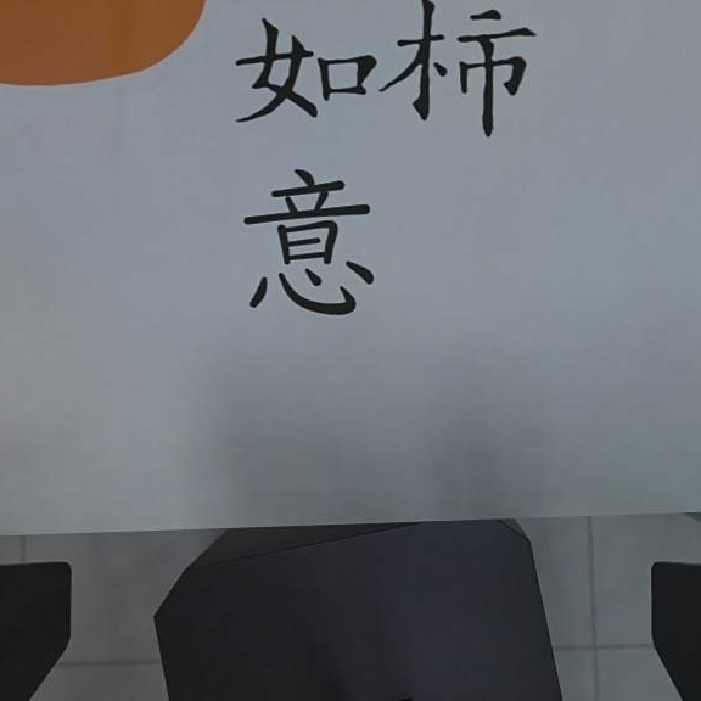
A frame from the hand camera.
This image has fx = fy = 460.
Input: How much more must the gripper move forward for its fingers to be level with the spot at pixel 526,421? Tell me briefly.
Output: 16.6 cm from the fingertips.
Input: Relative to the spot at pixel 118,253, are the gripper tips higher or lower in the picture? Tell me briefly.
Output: The gripper tips are lower in the picture.
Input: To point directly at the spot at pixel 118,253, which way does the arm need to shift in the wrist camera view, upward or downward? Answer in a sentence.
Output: Camera frame says up.
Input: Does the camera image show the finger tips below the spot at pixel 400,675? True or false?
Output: False.
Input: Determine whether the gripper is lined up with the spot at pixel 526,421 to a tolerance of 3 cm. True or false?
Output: false
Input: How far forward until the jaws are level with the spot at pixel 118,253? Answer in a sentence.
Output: The spot at pixel 118,253 is 16.7 cm ahead.
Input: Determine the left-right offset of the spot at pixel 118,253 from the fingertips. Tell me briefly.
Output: 14.6 cm to the left, roughly.
